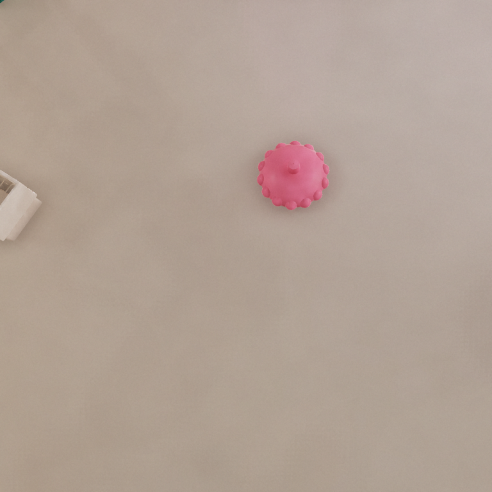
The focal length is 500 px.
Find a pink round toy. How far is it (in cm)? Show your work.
Position in the image: (287, 186)
Edge pixels: (291, 210), (294, 140)
Size in the image = √((294 − 291)² + (210 − 140)²) = 70 px
True size ≈ 2.6 cm
Distance from the camera = focal length × true size ÷ size in the image = 500 × 2.6 ÷ 70 = 18.6 cm
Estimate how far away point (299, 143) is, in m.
0.18
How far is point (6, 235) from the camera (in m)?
0.18
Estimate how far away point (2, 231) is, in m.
0.18
